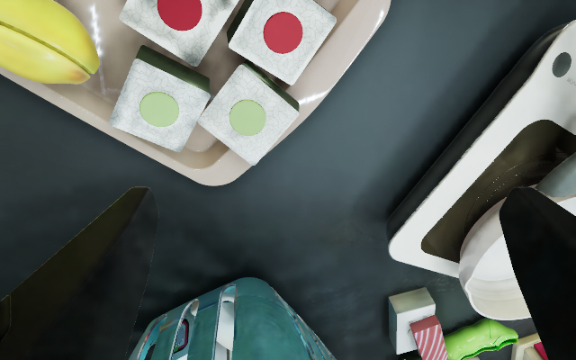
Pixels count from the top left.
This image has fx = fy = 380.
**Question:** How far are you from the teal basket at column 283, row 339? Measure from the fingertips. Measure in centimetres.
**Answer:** 17.0 centimetres

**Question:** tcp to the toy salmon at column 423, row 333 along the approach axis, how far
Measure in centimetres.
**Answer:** 8.8 centimetres

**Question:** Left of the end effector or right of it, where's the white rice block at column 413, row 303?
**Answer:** right

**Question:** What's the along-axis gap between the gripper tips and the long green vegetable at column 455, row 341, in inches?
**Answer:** 4.2 inches

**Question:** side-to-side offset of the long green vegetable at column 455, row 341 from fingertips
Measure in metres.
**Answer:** right: 0.164 metres

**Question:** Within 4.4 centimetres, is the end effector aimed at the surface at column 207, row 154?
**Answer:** no

